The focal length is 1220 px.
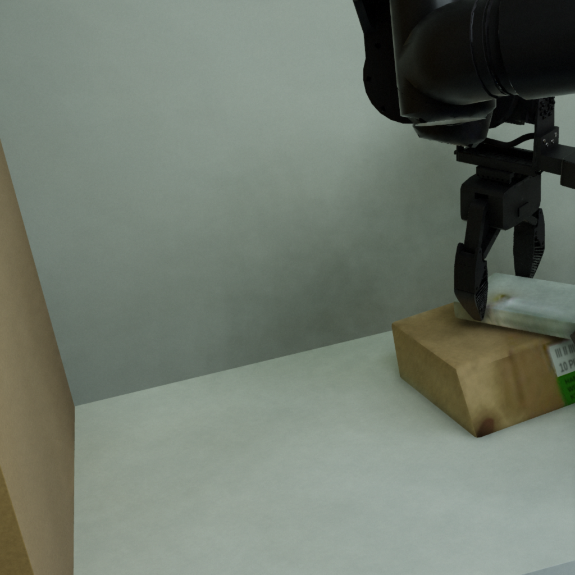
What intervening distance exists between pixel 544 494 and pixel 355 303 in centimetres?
46.8

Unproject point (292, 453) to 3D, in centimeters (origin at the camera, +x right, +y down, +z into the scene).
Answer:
(0.5, 18.1, 132.4)

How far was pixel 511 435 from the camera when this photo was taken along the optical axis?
1272 millimetres

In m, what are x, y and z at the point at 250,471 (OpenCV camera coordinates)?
(-0.040, 0.197, 1.304)

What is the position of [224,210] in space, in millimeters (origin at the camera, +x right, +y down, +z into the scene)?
(-77, -94, 1491)

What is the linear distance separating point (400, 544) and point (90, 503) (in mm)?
364

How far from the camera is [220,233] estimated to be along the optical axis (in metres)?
1.500

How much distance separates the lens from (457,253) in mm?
1311

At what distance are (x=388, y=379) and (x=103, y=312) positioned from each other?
0.362 m

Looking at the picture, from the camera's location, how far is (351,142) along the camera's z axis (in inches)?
58.62

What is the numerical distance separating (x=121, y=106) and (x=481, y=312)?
483 millimetres

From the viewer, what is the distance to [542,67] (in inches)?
32.95

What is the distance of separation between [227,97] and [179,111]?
0.059 metres

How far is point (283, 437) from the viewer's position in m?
1.361

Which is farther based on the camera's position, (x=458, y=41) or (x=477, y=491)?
(x=477, y=491)

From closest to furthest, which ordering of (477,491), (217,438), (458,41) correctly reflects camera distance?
(458,41) < (477,491) < (217,438)

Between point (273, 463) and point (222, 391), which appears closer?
point (273, 463)

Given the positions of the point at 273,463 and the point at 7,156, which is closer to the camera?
the point at 273,463

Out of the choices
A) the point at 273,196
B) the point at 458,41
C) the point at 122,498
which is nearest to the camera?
the point at 458,41

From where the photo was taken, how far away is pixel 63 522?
1.199m

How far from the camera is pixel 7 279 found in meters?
1.205

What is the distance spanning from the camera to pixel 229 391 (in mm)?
1500

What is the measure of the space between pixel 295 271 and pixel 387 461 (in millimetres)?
345
